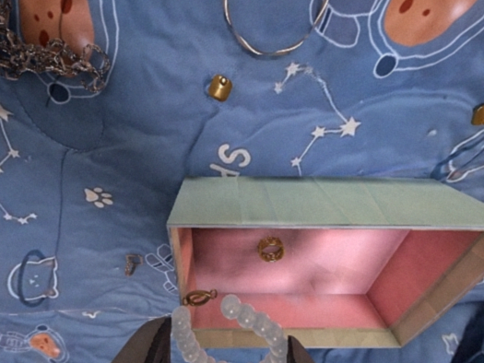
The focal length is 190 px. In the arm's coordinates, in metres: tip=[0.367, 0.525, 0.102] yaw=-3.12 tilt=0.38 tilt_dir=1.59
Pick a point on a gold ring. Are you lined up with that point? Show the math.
Gold ring: at (273, 259)
Spot straight below the gripper: (228, 234)
Offset right in the picture ≈ 0.041 m
Offset up in the picture ≈ -0.022 m
Picture right, in the arm's axes = (cos(yaw), sin(yaw)) = (cos(-3.12), sin(-3.12)) = (-1.000, -0.022)
Picture up, in the arm's axes = (-sin(yaw), cos(yaw)) = (0.022, -1.000)
Move = offset right × picture right + offset up × picture up = 0.041 × (-1.000, -0.022) + (-0.022) × (0.022, -1.000) = (-0.041, 0.021) m
Goal = tip + move = (0.367, 0.525) + (-0.041, 0.021) = (0.326, 0.546) m
Length of the move = √((-0.041)² + 0.021²) = 0.046 m
Lined up (within 0.02 m)? 0.046 ≥ 0.02, so no
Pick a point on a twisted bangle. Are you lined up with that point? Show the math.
Twisted bangle: at (289, 49)
Spot straight below the gripper: (228, 234)
Offset right in the picture ≈ 0.033 m
Offset up in the picture ≈ 0.139 m
Picture right, in the arm's axes = (cos(yaw), sin(yaw)) = (cos(-3.12), sin(-3.12)) = (-1.000, -0.022)
Picture up, in the arm's axes = (-sin(yaw), cos(yaw)) = (0.022, -1.000)
Move = offset right × picture right + offset up × picture up = 0.033 × (-1.000, -0.022) + 0.139 × (0.022, -1.000) = (-0.030, -0.140) m
Goal = tip + move = (0.367, 0.525) + (-0.030, -0.140) = (0.337, 0.385) m
Length of the move = √((-0.030)² + (-0.140)²) = 0.143 m
Lined up (within 0.02 m)? 0.143 ≥ 0.02, so no
